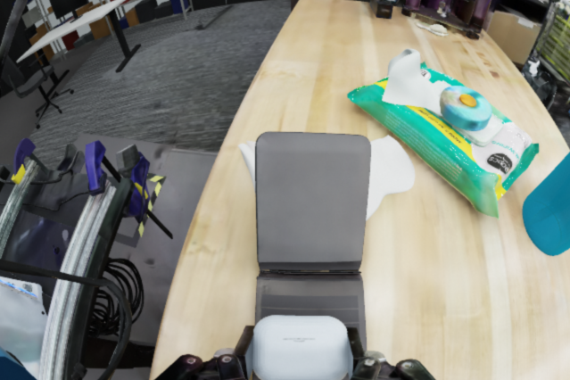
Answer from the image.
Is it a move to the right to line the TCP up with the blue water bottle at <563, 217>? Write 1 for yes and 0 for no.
1
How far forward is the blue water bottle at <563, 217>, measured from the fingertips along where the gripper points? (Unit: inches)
1.0 in
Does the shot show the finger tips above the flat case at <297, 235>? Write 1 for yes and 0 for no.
0
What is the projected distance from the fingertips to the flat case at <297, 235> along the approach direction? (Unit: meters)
0.057 m
